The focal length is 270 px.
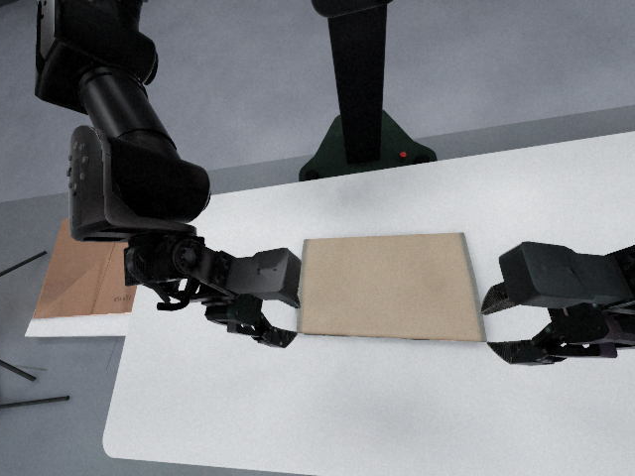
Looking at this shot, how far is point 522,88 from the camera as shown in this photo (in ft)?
5.243

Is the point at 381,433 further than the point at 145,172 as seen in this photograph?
Yes

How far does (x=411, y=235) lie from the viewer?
1.874 ft

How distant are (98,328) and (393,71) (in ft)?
7.893

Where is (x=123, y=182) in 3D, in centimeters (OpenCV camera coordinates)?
(-17.4, -4.9, 22.8)

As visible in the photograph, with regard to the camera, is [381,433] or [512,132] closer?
[381,433]

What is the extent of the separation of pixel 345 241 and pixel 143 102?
1.404 feet

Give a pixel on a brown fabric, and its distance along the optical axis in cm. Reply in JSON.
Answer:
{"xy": [395, 295], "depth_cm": 52.2}

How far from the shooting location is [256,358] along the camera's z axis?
0.542m

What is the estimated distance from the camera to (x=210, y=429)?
50.7 cm

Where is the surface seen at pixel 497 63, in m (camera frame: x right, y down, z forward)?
(1.092, -1.061, 1.694)

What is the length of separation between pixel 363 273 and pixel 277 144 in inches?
57.71

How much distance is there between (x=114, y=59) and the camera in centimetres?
34.9

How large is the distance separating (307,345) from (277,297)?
31.2 centimetres

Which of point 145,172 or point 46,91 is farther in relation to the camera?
point 46,91

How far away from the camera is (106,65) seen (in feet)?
1.067

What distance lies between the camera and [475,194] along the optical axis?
0.590 m

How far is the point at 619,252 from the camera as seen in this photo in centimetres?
22.7
